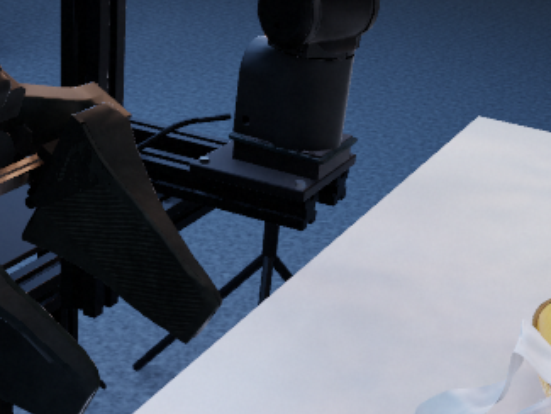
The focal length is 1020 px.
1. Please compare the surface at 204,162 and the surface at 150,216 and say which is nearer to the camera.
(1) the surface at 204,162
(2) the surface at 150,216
2
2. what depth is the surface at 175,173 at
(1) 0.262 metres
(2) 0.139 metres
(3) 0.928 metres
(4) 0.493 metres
3
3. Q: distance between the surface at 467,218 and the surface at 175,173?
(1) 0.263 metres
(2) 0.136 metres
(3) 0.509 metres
1
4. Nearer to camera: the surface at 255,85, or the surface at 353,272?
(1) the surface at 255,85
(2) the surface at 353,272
2
